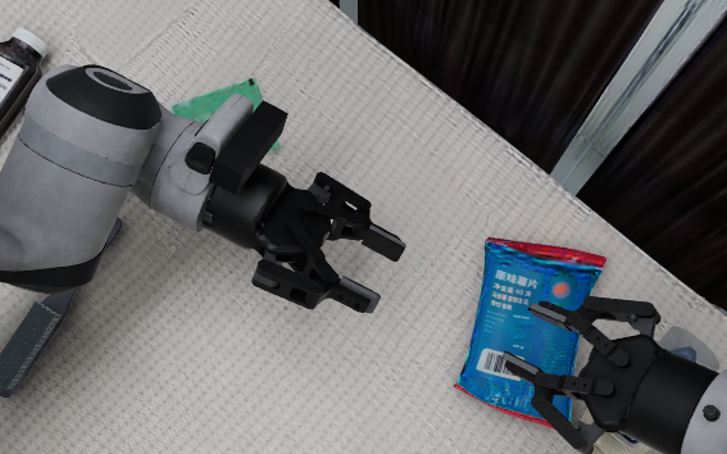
Q: What's the range from the camera to the grey brush at (36, 335)? Answer in cm. No need to be exact. Just the number.
A: 87
Q: Can you tell how far point (667, 376) is from the camera? Answer in cm. No need to be exact. Just the number.
A: 67
Q: Along the viewing direction, how far away is point (285, 257)? Answer in cm. No need to be exact. Just the number.
A: 77
